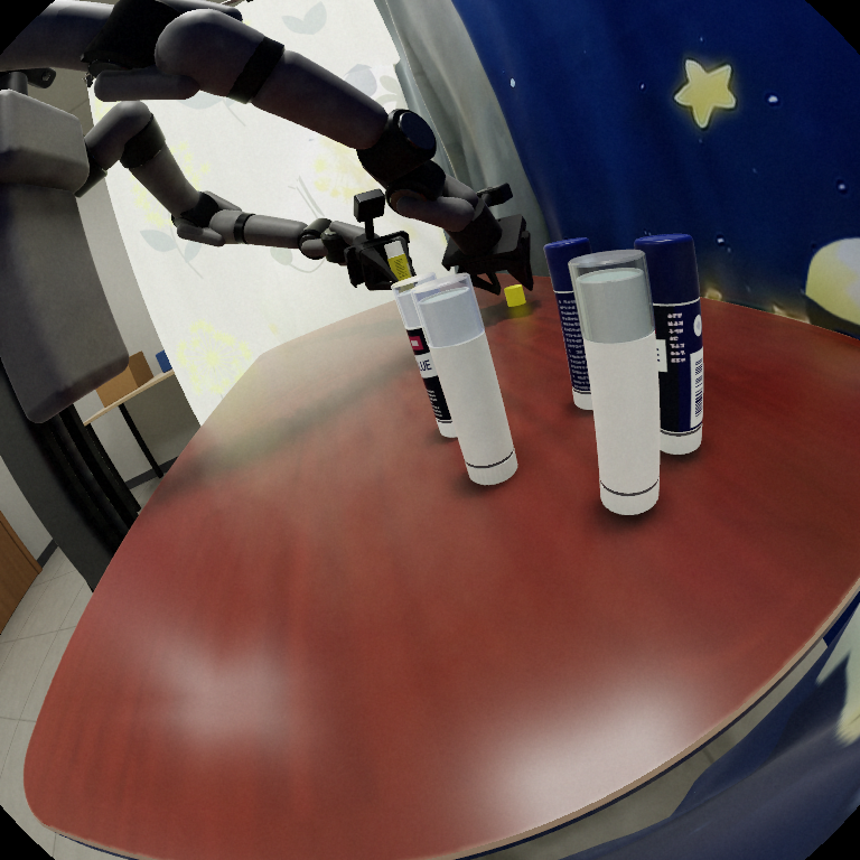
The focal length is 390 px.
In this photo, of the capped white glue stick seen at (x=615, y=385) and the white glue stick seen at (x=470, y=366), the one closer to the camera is the capped white glue stick.
